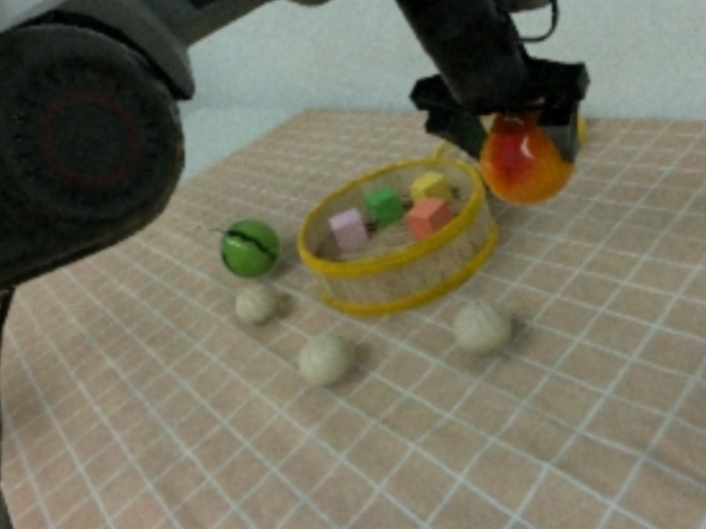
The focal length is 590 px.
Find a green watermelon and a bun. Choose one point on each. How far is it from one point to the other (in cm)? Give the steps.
Green watermelon: pixel (252, 255), depth ~ 72.2 cm
Bun: pixel (481, 317), depth ~ 50.0 cm
Offset in the image plane ~ 25.4 cm
Depth offset = 72.2 - 50.0 = 22.2 cm
Straight-line distance = sqrt(offset in the image plane**2 + depth offset**2) = sqrt(25.4**2 + 22.2**2) = 33.7 cm
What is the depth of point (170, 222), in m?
1.054
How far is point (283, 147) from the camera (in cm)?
120.0
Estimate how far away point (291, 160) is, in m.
1.116
